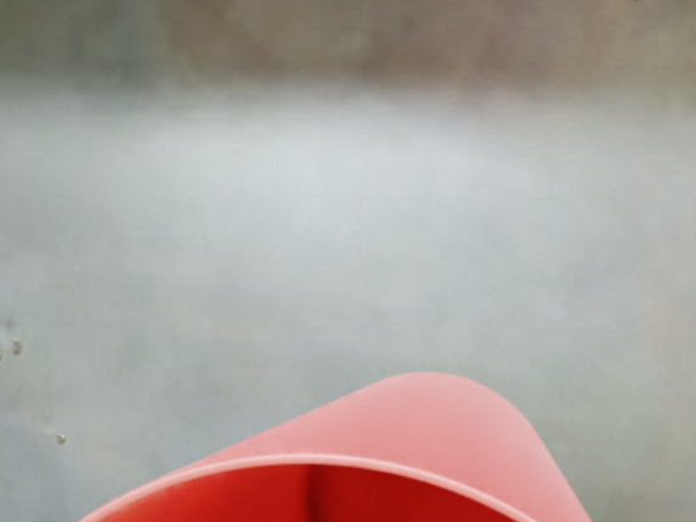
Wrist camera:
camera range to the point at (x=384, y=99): 0.341 meters
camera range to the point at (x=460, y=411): 0.195 meters
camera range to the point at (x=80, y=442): 0.363 meters
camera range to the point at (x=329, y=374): 0.351 meters
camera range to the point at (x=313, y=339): 0.350 meters
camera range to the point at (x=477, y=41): 0.335 meters
